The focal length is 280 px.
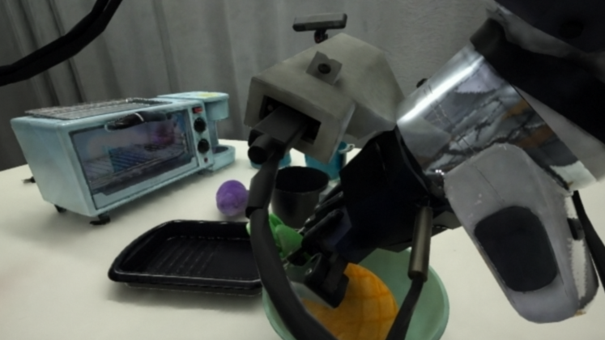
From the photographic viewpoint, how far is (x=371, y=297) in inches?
9.40

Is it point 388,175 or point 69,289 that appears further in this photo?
point 69,289

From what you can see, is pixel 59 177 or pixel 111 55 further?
pixel 111 55

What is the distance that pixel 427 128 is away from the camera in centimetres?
13.2

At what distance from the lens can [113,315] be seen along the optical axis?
0.36 meters

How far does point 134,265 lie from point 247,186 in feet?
1.06

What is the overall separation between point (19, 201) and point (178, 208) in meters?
0.42

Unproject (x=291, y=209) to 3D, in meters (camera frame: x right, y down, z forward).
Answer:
(-0.017, 0.068, 0.487)

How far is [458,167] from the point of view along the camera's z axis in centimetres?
12.2

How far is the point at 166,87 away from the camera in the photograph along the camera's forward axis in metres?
1.42

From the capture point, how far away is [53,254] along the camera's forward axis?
485 millimetres

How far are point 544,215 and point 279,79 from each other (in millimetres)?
111

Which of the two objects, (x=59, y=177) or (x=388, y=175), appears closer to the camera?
(x=388, y=175)

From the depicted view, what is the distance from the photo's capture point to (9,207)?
667mm

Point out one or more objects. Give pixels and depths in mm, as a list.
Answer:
- purple toy vegetable (227, 191): 555 mm
- black baking tray (227, 249): 466 mm
- silver tray (63, 116): 581 mm
- light blue toaster oven (163, 150): 654 mm

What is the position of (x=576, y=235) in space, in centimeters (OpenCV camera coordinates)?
(11.1, 2.7, 11.2)

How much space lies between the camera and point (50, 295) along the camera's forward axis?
1.299 feet

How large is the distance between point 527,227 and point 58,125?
2.029ft
